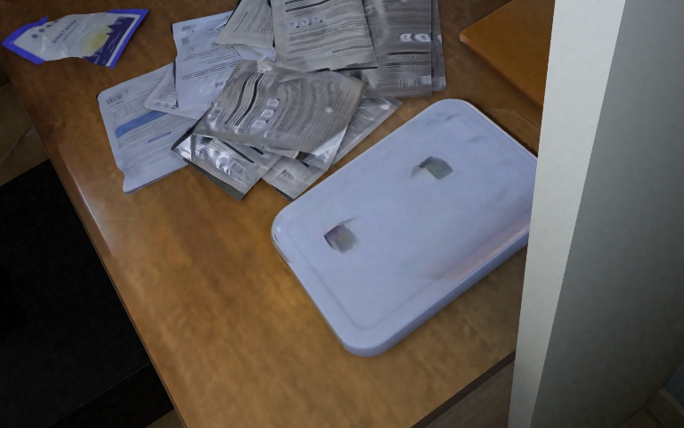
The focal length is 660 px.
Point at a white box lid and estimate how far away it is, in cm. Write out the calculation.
Location: (354, 265)
Edges: (308, 297), (523, 147)
Apparent size = sqrt((523 - 308)^2 + (297 - 147)^2) = 262 px
True size: about 25.3 cm
Distance from the camera = focal length * true size / apparent size = 660 * 25.3 / 262 = 63.7 cm
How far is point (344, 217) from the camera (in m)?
0.645
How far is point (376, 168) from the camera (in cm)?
66.7
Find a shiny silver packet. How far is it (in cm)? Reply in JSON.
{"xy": [215, 161], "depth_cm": 71.7}
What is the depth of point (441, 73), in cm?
74.0
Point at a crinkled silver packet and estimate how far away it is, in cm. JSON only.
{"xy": [269, 104], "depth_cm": 73.9}
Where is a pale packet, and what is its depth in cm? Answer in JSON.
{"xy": [205, 75], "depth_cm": 79.4}
